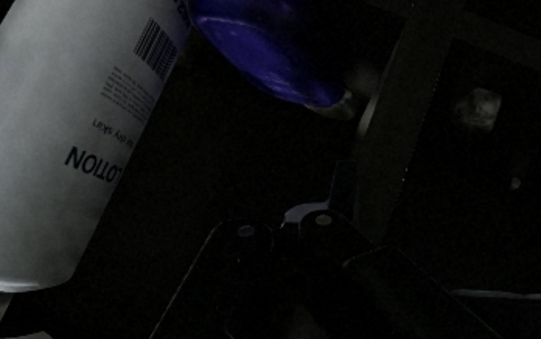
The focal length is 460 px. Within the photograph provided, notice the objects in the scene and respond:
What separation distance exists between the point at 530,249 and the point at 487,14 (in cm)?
23.2

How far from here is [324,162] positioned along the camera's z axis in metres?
0.411

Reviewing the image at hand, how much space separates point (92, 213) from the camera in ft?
0.844

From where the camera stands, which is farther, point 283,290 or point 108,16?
point 108,16

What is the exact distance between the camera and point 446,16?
222 millimetres

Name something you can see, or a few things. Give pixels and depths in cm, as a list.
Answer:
- white pump bottle [55,94]: 22.3 cm

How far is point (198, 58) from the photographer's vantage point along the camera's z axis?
0.413 metres

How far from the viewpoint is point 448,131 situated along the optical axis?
1.104ft

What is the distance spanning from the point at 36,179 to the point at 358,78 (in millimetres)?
196

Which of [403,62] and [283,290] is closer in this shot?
[283,290]

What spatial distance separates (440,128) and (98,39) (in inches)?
9.22

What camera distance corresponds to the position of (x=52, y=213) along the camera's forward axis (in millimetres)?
231

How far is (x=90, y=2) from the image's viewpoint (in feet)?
0.749

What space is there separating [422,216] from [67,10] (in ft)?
0.993

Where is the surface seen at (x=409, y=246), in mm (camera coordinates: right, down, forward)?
(123, 68, 393)

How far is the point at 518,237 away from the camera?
387 mm

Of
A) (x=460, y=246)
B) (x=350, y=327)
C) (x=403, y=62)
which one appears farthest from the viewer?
(x=460, y=246)

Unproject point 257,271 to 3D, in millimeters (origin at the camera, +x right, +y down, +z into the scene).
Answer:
(-2, 24, 111)
